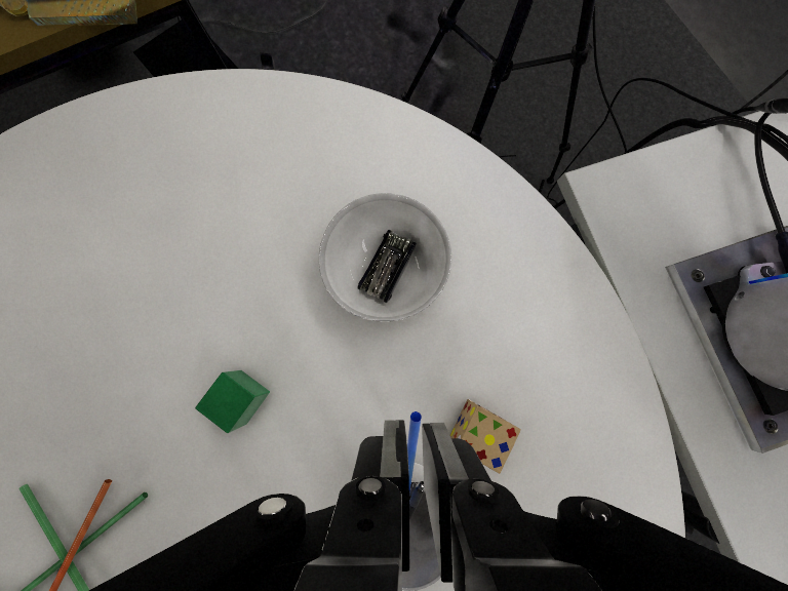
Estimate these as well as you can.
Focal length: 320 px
In the pointing direction, the distance still to close between the jaws and the green block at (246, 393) is 26.7 cm.
In the pointing direction, the distance still to close between the jaws and the spot at (366, 228) is 32.1 cm.
In the pointing direction, the distance still to close between the jaws and the spot at (420, 566) is 21.6 cm.
In the pointing direction, the distance still to close between the jaws and the spot at (572, 473) is 29.9 cm.
To reach the green block, the hand has to go left.
To line the gripper up with the spot at (420, 566), it needs to move 2.0 cm to the right.
Measured sideways from the fingers, the position of the spot at (366, 228) is 4.2 cm to the left.
